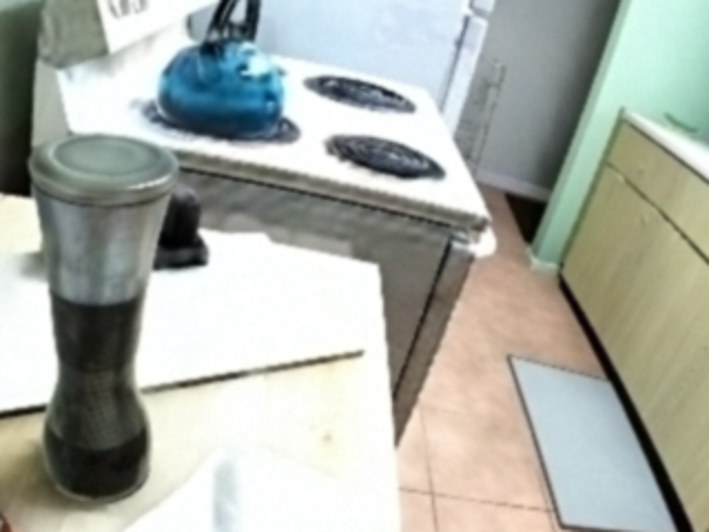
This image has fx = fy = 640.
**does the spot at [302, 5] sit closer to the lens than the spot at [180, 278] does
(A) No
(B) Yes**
A

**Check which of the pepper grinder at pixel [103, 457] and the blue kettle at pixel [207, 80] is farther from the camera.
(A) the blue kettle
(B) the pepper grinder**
A

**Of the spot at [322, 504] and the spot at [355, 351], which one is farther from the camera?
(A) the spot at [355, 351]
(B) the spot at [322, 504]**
A

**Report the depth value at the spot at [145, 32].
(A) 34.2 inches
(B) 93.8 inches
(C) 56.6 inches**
A

